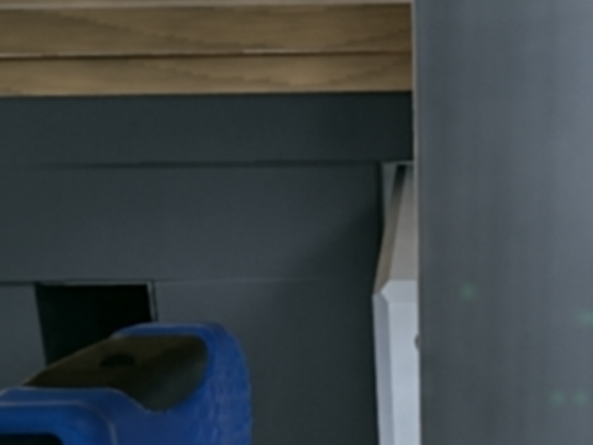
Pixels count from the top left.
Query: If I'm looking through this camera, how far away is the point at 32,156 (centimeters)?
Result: 14.3 centimeters, roughly.
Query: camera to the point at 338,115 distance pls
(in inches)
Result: The depth is 5.4 inches.
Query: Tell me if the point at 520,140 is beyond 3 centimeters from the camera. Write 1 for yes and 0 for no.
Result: 1
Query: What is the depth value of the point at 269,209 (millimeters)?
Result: It's roughly 142 millimeters from the lens.
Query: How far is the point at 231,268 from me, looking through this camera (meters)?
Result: 0.145 meters.
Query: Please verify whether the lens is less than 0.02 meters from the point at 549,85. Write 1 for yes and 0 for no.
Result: 0
